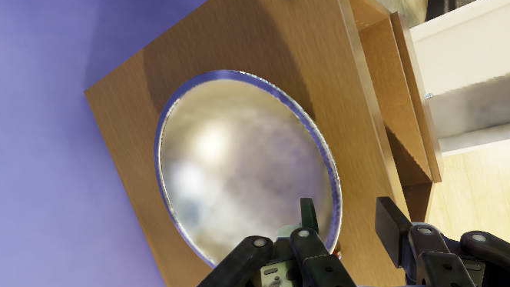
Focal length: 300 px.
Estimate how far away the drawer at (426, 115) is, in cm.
62.1
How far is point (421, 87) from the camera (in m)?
0.635
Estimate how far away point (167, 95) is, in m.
0.370
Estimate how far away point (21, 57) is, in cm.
40.5
